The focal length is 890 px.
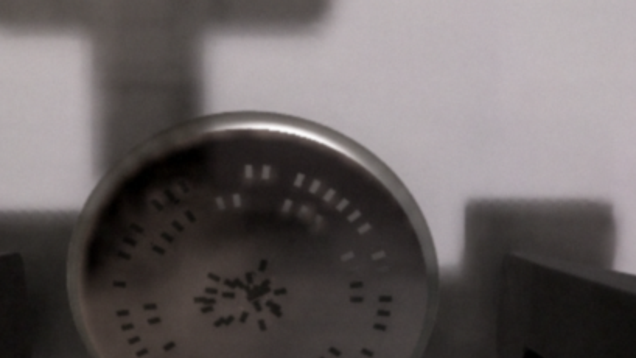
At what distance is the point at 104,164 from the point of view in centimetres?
11.9

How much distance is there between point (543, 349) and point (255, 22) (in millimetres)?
53

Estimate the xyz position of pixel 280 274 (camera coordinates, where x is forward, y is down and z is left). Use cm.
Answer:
(12.2, 1.3, 0.5)

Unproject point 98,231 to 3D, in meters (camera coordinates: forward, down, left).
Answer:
(0.120, 0.007, 0.030)

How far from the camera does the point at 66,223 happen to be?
12.2cm

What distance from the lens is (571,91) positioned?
11.5 centimetres

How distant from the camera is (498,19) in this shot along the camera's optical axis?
0.112 metres

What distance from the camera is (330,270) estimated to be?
0.122 meters

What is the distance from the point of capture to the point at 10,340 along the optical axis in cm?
10.9

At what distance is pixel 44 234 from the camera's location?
0.123 metres

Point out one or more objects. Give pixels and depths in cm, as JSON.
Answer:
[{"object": "round silver disc", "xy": [235, 246], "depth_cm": 12.1}]

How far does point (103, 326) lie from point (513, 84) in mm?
66

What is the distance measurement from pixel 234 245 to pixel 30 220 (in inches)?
1.11

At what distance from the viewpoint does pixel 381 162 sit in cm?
11.8
